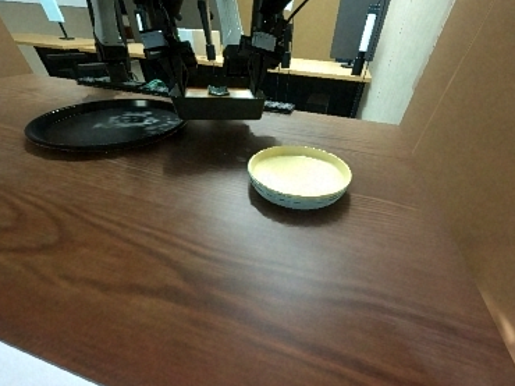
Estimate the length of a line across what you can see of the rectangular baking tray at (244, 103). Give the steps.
True size ≈ 17.8 cm
Edge pixels: (170, 97), (265, 97)
Apparent size = 265 - 170 = 95 px
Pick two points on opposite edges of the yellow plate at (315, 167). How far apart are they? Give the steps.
True size ≈ 18.4 cm
Edge pixels: (250, 172), (350, 172)
Apparent size = 350 - 250 = 100 px
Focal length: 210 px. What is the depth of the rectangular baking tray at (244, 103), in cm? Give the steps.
Distance from the camera = focal length · true size / apparent size = 210 · 17.8 / 95 = 39.3 cm
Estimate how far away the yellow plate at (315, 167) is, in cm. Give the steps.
Distance from the camera = focal length · true size / apparent size = 210 · 18.4 / 100 = 38.6 cm
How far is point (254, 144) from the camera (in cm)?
53.1
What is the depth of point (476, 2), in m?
0.406
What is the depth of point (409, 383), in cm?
18.4
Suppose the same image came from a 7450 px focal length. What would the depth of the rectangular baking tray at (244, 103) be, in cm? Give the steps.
Distance from the camera = focal length · true size / apparent size = 7450 · 17.8 / 95 = 1395.9 cm
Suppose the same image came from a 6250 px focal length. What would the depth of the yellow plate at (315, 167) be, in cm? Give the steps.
Distance from the camera = focal length · true size / apparent size = 6250 · 18.4 / 100 = 1150.0 cm
